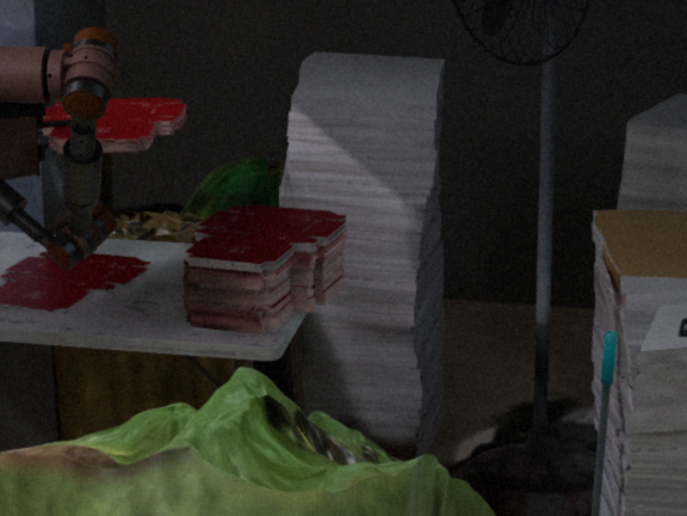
What is the distance between the camera and the teal handle located at (x=610, y=350)? (in metres) 3.56m.
How far from the camera would you say the spot at pixel (x=330, y=214) is? (in metres) 3.84m.
Does the spot at pixel (x=345, y=287) lie farther from the camera than the spot at pixel (x=22, y=473)? Yes.
Need to know the nearer one: the spot at pixel (x=109, y=352) or the spot at pixel (x=209, y=479). The spot at pixel (x=209, y=479).
